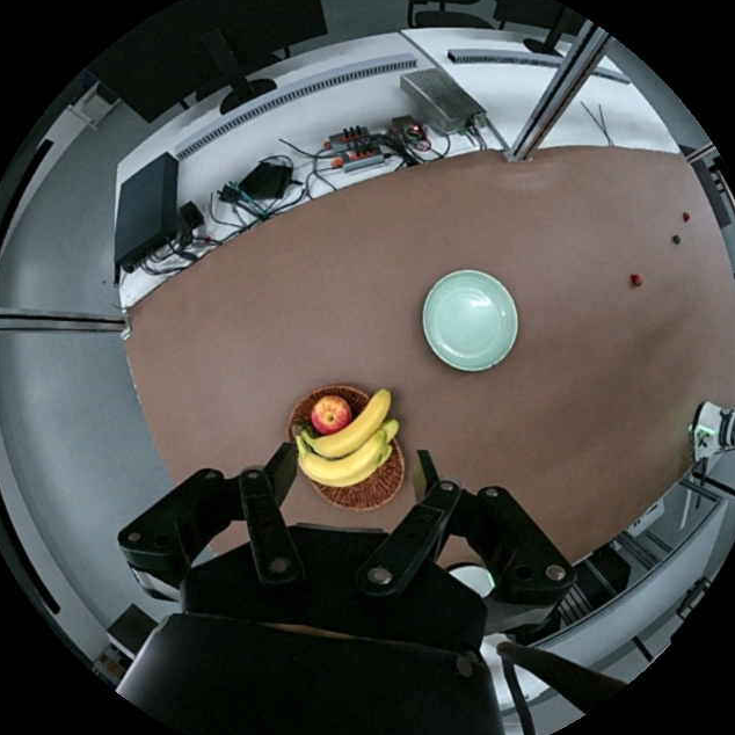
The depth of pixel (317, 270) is 56 centimetres.
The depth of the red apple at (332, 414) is 51 centimetres.
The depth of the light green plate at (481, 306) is 54 centimetres.
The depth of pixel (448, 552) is 59 centimetres.
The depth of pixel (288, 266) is 57 centimetres.
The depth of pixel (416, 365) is 56 centimetres.
